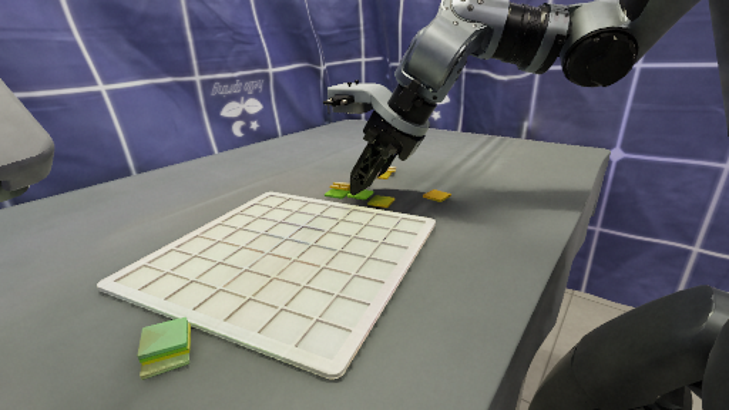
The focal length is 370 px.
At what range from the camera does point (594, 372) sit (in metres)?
0.39

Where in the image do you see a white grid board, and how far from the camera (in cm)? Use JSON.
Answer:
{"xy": [336, 276], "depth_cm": 30.7}

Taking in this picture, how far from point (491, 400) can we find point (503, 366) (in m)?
0.03

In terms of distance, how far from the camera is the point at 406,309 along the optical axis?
0.27 meters

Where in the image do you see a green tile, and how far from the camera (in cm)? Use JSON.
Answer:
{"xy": [172, 332], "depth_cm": 23.5}

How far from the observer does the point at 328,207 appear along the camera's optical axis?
1.428ft

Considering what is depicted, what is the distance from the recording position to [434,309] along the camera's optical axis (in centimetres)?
27.1

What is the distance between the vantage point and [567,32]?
35.8cm

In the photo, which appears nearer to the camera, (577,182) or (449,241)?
(449,241)

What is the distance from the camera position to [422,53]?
35.5cm

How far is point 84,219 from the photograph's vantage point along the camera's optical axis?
16.90 inches

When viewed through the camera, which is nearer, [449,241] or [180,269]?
[180,269]

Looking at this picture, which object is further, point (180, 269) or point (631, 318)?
point (631, 318)

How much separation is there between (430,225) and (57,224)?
16.70 inches

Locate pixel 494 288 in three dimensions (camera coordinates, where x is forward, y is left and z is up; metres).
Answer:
(0.293, -0.105, -0.067)

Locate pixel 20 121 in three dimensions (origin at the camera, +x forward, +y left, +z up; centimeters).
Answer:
(10.5, 9.9, 2.4)

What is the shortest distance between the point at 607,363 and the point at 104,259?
0.51 m

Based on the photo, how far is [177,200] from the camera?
1.576 feet

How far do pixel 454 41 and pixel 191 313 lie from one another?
32.7 centimetres
